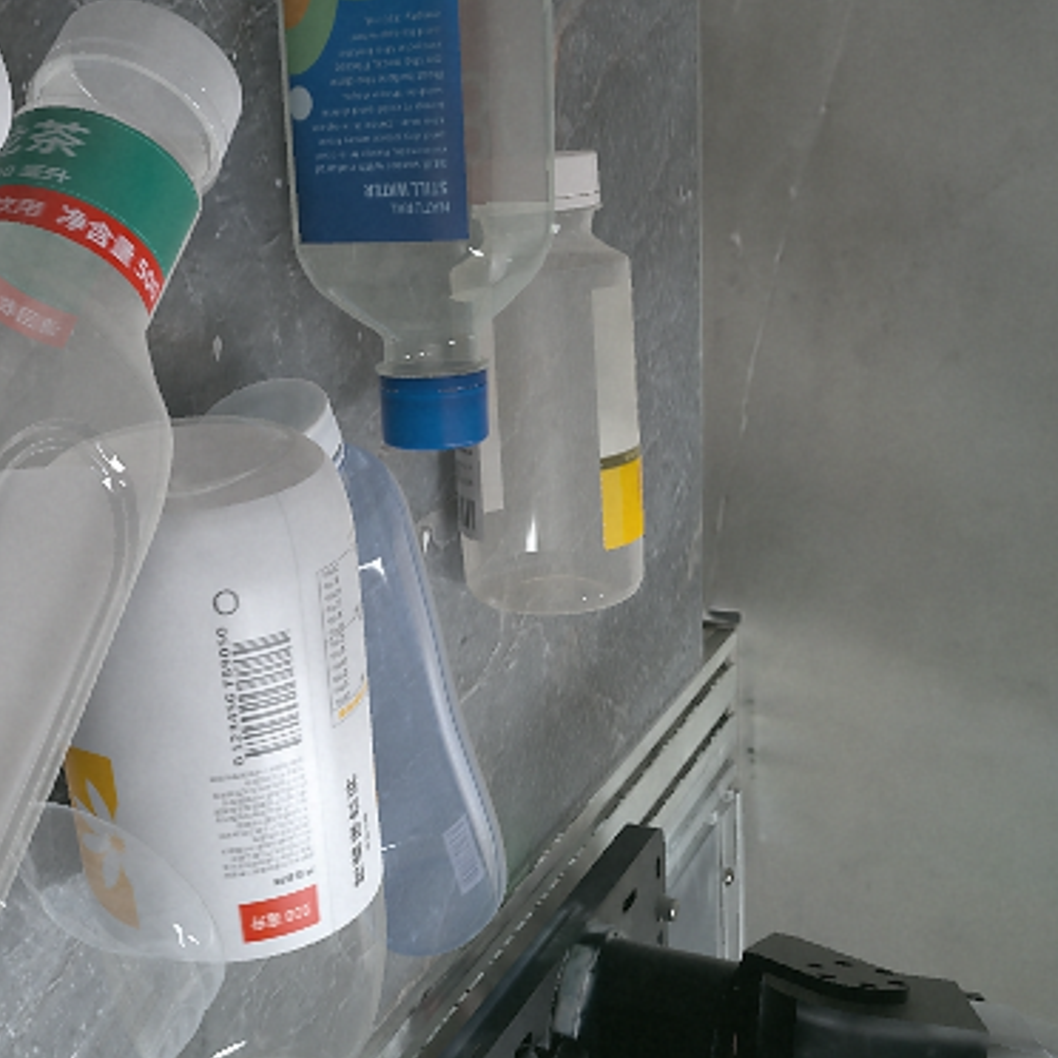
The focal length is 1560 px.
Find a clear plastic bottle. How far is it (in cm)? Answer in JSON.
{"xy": [382, 95], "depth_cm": 39.3}
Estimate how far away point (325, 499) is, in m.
0.315
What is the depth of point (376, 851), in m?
0.352
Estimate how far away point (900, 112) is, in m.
0.748
